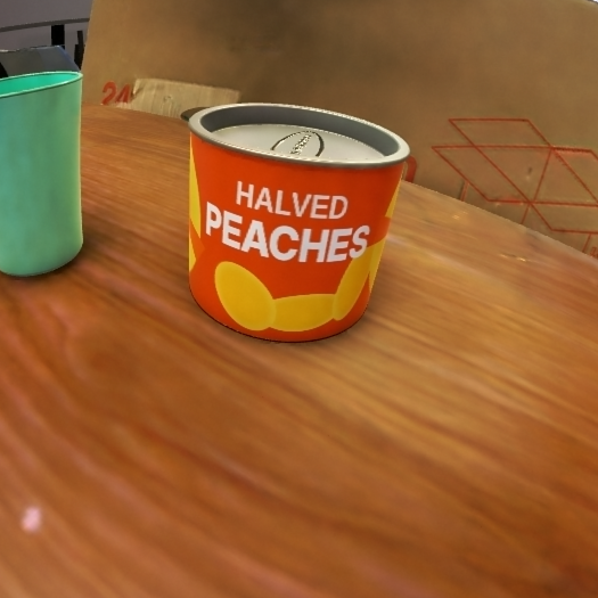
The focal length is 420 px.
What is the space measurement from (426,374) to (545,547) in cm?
6.2

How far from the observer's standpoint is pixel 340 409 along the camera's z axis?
10.9 cm

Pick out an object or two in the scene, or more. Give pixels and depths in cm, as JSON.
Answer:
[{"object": "green cup", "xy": [7, 119], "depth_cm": 9.3}]

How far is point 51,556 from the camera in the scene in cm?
6.4

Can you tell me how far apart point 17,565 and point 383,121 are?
1.043 feet

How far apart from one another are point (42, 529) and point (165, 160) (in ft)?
0.722

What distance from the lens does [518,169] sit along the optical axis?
259mm

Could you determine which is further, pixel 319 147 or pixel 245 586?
pixel 319 147

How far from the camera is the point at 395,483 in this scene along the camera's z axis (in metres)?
0.092

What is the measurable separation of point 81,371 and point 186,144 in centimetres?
20.9

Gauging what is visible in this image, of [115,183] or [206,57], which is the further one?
[206,57]

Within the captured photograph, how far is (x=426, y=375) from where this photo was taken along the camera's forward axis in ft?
0.406

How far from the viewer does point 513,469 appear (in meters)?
0.098

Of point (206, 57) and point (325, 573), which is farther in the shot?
point (206, 57)

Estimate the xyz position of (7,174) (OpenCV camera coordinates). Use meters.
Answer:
(-0.088, -0.038, 0.104)

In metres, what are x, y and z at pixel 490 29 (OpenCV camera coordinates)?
(0.136, -0.183, 0.230)

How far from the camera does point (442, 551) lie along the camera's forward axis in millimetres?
79

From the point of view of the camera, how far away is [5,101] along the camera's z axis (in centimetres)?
9.0
